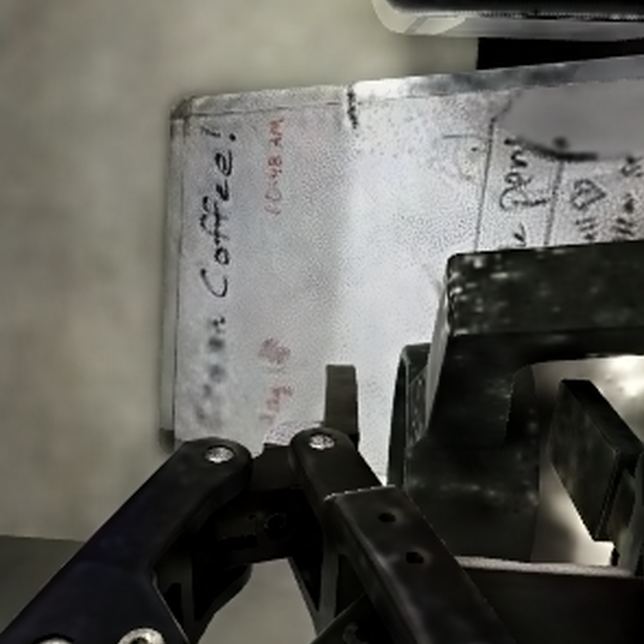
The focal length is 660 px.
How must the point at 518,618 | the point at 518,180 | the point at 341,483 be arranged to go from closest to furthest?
the point at 518,618
the point at 341,483
the point at 518,180

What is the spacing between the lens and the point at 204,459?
11.3cm

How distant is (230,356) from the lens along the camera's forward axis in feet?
1.683

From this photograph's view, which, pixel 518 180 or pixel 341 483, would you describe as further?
pixel 518 180

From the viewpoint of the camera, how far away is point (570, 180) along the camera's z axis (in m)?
0.416

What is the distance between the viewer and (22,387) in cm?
55.3

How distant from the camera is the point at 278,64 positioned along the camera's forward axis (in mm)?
539

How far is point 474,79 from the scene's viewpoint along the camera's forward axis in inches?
17.28

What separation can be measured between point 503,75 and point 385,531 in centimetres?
40.1

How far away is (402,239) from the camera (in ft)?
1.503

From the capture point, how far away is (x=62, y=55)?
0.547 meters

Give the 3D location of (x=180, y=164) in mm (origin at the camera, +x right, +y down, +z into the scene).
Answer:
(-111, -121, 531)

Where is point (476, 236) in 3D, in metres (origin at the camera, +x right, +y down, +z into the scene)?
(0.100, -0.054, 0.438)

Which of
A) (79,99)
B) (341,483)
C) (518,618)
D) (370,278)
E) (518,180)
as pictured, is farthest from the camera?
(79,99)

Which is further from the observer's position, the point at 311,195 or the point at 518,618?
the point at 311,195

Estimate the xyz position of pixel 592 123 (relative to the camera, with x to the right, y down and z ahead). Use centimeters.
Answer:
(16.1, -11.7, 41.1)

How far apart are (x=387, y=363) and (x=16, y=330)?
31.5cm

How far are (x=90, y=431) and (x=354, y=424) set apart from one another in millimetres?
470

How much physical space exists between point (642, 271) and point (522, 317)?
0.027 m

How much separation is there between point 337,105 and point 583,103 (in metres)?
0.161

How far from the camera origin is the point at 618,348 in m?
0.146

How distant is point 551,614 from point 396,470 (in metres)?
0.199
